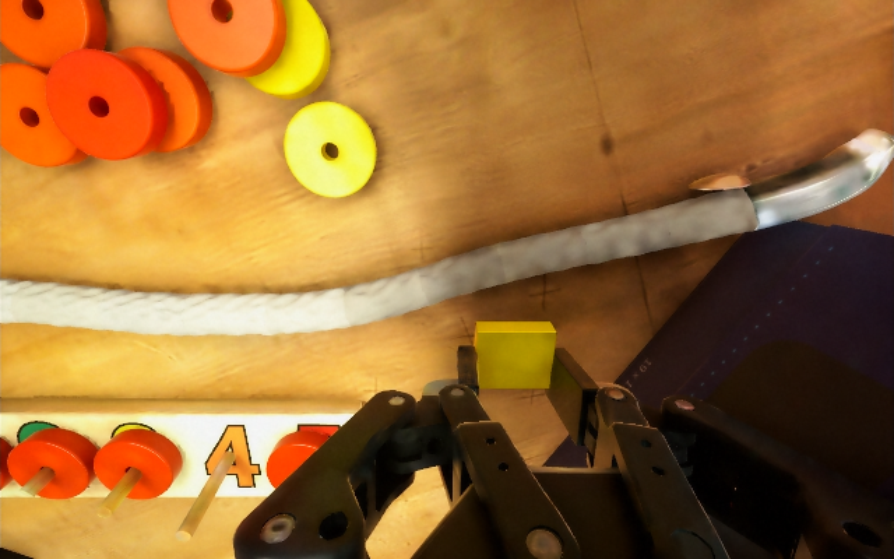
Query: Estimate the left/right move needed to align the gripper with the yellow ring @ (298,80).
Options: 8.3 cm right | 8.3 cm left
Result: 8.3 cm left
Query: distance camera the yellow ring @ (298,80)
Options: 24.1 cm | 14.4 cm | 8.6 cm | 40.4 cm
Result: 14.4 cm
Query: Gripper-to-blue box @ (651,371) alignment offset, please.
Options: 7.1 cm right; 1.1 cm down | 7.1 cm left; 1.1 cm down
Result: 7.1 cm right; 1.1 cm down
